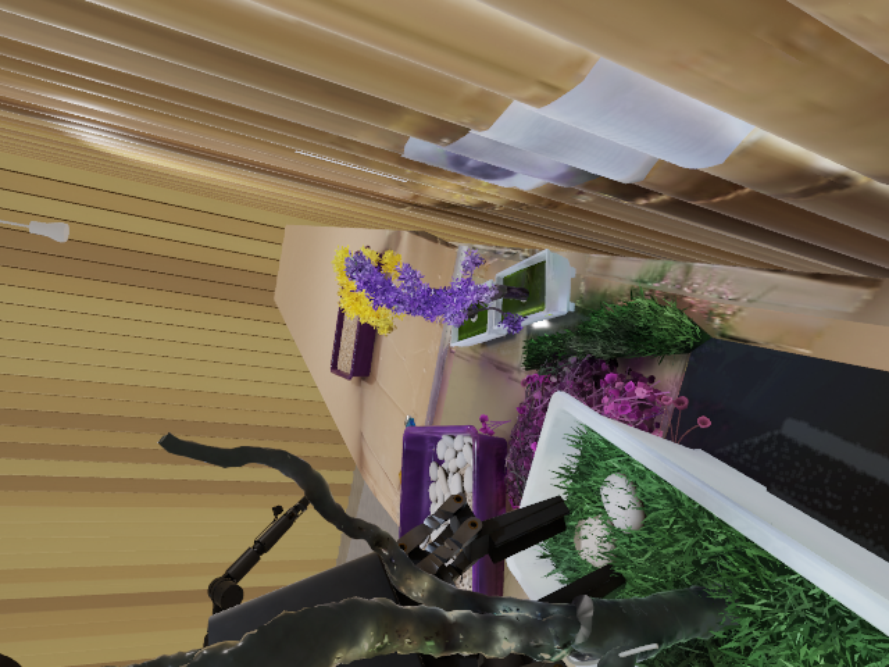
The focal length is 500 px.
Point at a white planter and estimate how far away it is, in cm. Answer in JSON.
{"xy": [752, 563], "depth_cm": 22.4}
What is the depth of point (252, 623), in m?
0.255
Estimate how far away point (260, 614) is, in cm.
25.8
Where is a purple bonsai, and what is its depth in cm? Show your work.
Position in the image: (524, 302)
Edge pixels: (360, 291), (570, 291)
Span in pixels = 570 − 360 = 210 px
Actual span ≈ 21.2 cm
Distance = focal length × actual span / span in pixels = 500 × 21.2 / 210 = 50.5 cm
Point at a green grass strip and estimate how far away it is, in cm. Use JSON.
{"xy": [653, 320], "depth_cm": 40.1}
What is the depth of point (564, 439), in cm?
33.8
